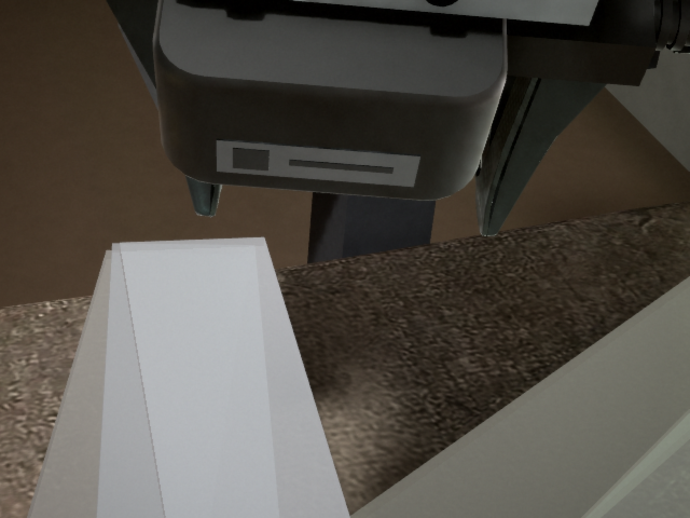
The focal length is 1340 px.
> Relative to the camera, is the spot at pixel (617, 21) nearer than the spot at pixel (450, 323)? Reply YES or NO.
YES.
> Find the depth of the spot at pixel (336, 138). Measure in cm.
16.2
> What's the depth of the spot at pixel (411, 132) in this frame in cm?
16.0
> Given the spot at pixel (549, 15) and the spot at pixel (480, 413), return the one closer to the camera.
spot at pixel (549, 15)
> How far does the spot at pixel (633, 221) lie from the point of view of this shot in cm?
44.3
